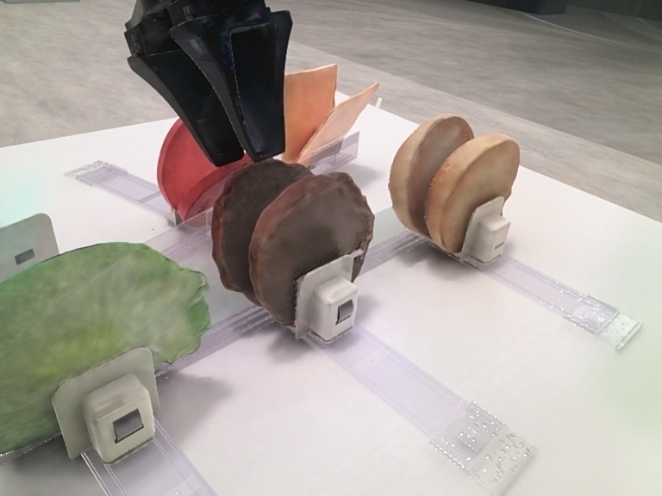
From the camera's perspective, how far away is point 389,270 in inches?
14.73

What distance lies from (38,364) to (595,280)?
0.36m

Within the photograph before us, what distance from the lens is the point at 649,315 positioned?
0.35 m

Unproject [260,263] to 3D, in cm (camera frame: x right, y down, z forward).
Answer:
(-3.5, 0.8, 25.8)

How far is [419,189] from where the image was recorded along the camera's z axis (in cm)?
36.3

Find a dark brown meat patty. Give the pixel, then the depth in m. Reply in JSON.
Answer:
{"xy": [289, 252], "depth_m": 0.269}

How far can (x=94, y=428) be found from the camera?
8.28 inches

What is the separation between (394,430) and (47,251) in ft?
0.78

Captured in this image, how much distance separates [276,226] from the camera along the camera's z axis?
0.832 feet

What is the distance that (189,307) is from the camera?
0.24m

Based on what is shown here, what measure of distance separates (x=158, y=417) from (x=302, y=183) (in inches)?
5.38

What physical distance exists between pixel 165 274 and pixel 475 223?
0.23 m

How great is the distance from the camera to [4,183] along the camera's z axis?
436 mm

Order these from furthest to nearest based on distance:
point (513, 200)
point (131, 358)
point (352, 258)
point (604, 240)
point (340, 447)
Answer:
point (513, 200) > point (604, 240) > point (352, 258) > point (340, 447) > point (131, 358)

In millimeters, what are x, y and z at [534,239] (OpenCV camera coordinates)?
(170, -7, 430)

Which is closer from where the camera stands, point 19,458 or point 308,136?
point 19,458

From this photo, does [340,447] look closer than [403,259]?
Yes

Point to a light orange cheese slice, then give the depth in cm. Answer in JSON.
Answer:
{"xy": [346, 110], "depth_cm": 44.6}

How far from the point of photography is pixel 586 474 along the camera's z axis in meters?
0.24
